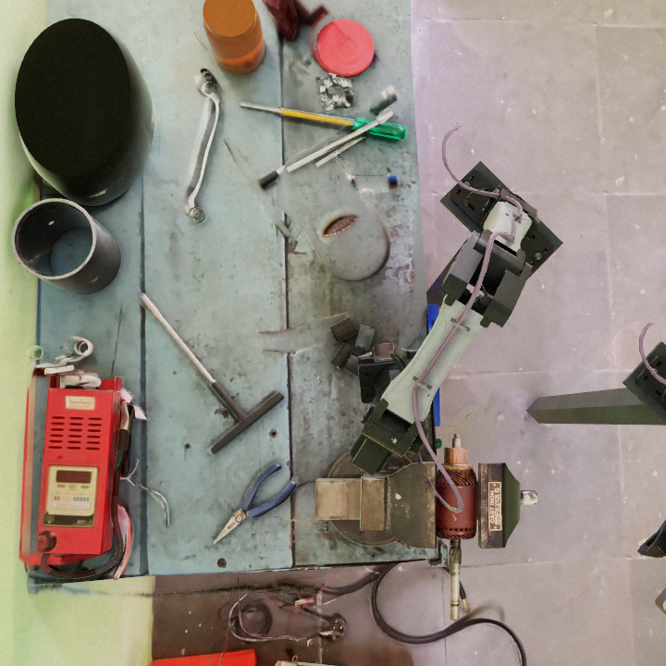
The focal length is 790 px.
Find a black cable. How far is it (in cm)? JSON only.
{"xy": [510, 633], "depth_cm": 219.5}
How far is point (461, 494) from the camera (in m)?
1.196
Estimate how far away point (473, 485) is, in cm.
121.2
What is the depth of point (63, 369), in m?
1.299
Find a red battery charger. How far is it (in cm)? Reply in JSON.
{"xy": [91, 467], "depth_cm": 125.0}
